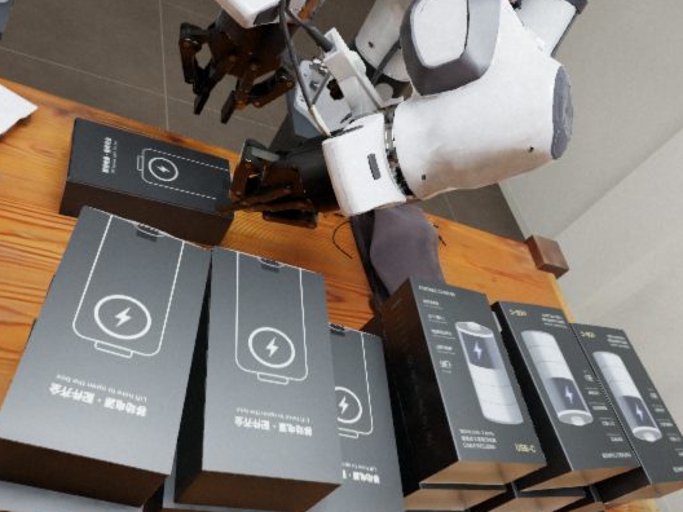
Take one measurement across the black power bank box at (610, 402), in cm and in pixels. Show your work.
Real span ≈ 21.6 cm
Edges: (570, 323), (658, 497)
Apparent span = √((658 - 570)² + (497 - 323)²) = 195 px
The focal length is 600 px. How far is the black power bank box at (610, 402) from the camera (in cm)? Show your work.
Distance = focal length · real span / apparent span = 600 · 21.6 / 195 = 66.5 cm
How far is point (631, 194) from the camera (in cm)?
205.4
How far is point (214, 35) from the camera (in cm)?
61.1
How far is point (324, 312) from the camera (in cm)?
48.6
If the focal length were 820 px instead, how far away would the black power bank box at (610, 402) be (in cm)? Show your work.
Distance = focal length · real span / apparent span = 820 · 21.6 / 195 = 90.8 cm
